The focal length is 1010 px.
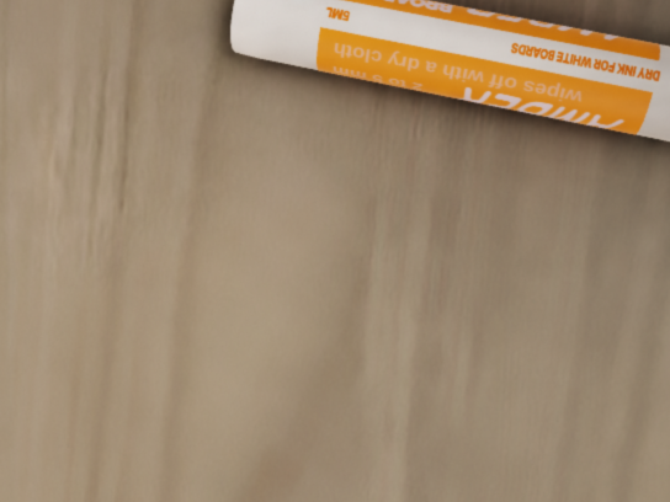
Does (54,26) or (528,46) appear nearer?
(528,46)

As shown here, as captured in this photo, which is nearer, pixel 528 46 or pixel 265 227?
pixel 528 46

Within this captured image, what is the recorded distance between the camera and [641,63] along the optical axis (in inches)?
7.34

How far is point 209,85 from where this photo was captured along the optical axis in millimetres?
214

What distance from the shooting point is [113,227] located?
8.66 inches

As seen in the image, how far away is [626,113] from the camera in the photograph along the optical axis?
0.189 metres

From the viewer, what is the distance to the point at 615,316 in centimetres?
20.8

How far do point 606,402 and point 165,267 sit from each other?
0.097m

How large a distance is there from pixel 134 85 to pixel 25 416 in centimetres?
7.8

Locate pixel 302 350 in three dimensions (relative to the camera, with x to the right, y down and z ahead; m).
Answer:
(-0.007, 0.021, 0.217)

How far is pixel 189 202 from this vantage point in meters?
0.217

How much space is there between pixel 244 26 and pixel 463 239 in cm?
6.2

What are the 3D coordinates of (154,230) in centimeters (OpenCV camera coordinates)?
(-3.9, -0.4, 21.9)

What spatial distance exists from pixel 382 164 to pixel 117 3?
0.219 feet

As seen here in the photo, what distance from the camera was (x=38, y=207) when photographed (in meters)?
0.222

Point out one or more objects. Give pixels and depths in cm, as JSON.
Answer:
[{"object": "orange marker", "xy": [600, 75], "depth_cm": 18.7}]

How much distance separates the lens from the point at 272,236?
216 mm
